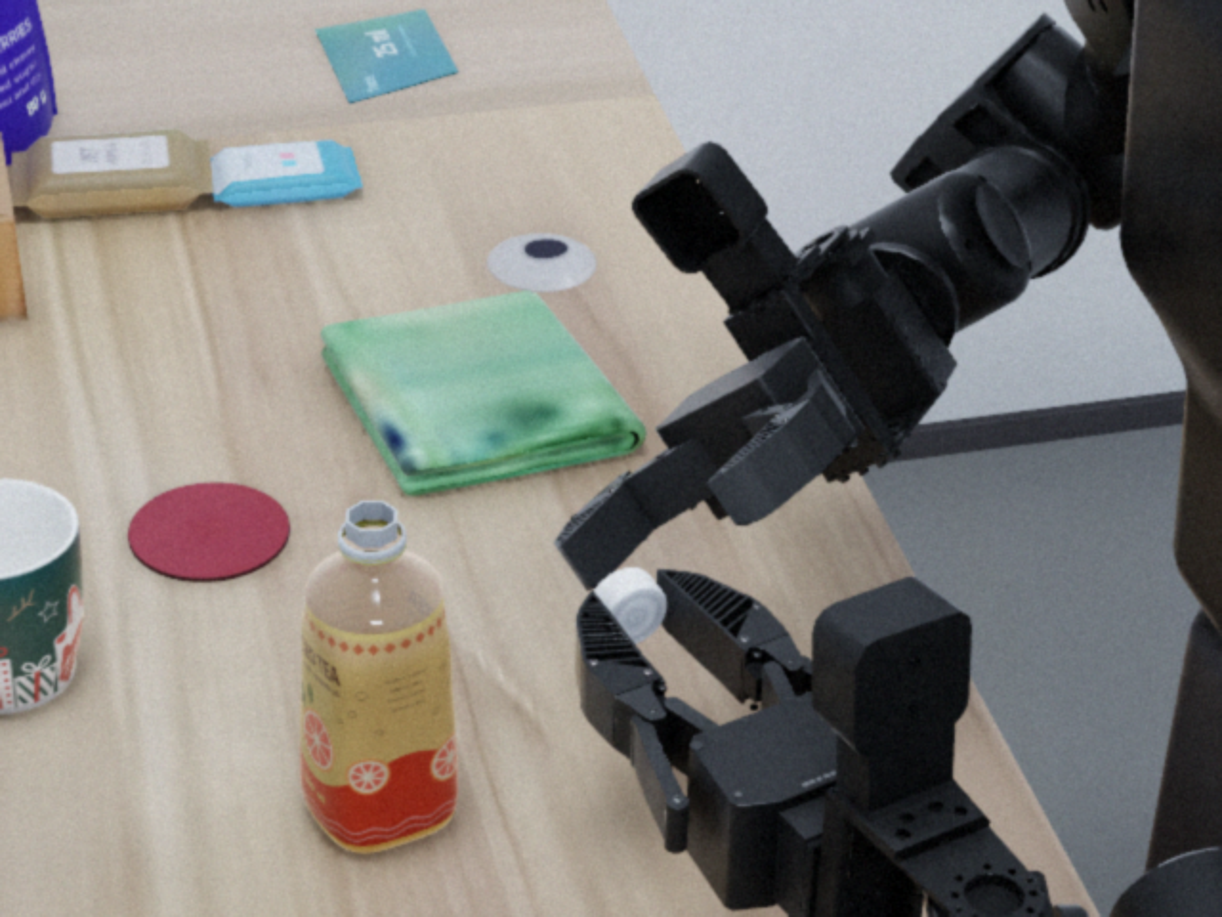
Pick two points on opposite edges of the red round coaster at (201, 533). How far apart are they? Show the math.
Physical size ≈ 9.2 cm
Edges: (128, 532), (289, 532)
Size in the image = 289 − 128 = 161 px
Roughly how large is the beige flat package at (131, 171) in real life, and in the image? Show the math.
Physical size ≈ 13.3 cm
Edges: (13, 179), (211, 166)
Size in the image = √((211 − 13)² + (179 − 166)²) = 198 px
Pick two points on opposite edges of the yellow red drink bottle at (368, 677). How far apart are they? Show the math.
Physical size ≈ 7.5 cm
Edges: (301, 677), (452, 677)
Size in the image = 452 − 301 = 151 px
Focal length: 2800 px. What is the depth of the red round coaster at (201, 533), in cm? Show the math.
Depth = focal length × physical size ÷ size in the image = 2800 × 9.2 ÷ 161 = 160.0 cm
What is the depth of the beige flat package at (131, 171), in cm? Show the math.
Depth = focal length × physical size ÷ size in the image = 2800 × 13.3 ÷ 198 = 188.1 cm
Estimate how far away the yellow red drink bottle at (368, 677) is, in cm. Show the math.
Depth = focal length × physical size ÷ size in the image = 2800 × 7.5 ÷ 151 = 139.1 cm
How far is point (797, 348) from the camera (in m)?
1.301
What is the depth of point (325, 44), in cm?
210.3
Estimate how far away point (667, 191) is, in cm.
136.0
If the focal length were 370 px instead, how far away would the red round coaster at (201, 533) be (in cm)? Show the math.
Depth = focal length × physical size ÷ size in the image = 370 × 9.2 ÷ 161 = 21.1 cm
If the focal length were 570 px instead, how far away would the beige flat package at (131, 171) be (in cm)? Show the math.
Depth = focal length × physical size ÷ size in the image = 570 × 13.3 ÷ 198 = 38.3 cm
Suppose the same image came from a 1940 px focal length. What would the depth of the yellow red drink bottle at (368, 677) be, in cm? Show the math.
Depth = focal length × physical size ÷ size in the image = 1940 × 7.5 ÷ 151 = 96.4 cm
